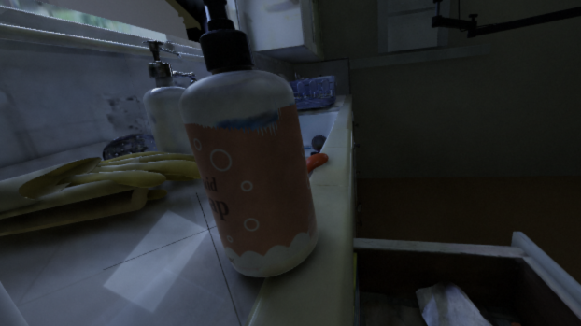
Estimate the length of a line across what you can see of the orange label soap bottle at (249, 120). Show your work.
Actual size ≈ 6.1 cm
Endpoints: (188, 139), (296, 106)
Apparent size = √((296 − 188)² + (139 − 106)²) = 113 px
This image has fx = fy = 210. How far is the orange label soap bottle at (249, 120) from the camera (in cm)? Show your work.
Distance from the camera = focal length × actual size / apparent size = 210 × 6.1 / 113 = 11.3 cm
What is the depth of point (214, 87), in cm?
10.3
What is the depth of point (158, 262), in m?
0.158
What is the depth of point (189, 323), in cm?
11.3
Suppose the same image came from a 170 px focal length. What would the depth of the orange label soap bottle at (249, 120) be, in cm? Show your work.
Distance from the camera = focal length × actual size / apparent size = 170 × 6.1 / 113 = 9.2 cm
